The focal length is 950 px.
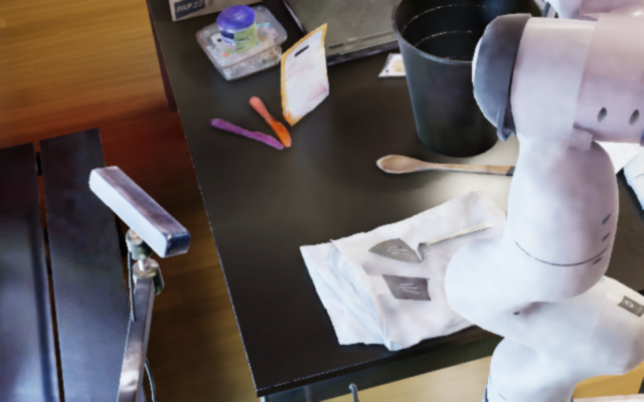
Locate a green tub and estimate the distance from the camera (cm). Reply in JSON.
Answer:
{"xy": [237, 16], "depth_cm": 201.9}

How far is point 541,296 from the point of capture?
1003 millimetres

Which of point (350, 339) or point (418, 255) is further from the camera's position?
point (418, 255)

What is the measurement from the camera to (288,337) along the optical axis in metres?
1.57

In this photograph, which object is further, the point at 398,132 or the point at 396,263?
the point at 398,132

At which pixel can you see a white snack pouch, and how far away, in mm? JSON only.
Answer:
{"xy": [306, 95], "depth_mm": 1949}

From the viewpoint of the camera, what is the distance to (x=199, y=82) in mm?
2070

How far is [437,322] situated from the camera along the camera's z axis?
61.51 inches

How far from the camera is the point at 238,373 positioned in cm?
243.4

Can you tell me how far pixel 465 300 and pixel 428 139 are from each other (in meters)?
0.78

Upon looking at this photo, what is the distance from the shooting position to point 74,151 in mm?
2401

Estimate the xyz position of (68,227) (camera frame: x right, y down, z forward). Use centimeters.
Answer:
(-59.2, 6.2, 221.3)

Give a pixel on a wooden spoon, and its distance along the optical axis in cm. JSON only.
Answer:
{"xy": [387, 166], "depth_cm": 184.3}

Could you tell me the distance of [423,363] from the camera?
1.62m

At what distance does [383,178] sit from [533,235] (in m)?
0.92

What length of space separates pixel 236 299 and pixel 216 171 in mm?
332

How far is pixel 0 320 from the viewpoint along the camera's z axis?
6.664 ft

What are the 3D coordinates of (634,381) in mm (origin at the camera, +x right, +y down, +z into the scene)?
(780, 451, 2363)

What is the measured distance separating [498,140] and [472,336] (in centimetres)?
48.8

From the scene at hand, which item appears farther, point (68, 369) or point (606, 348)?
point (68, 369)
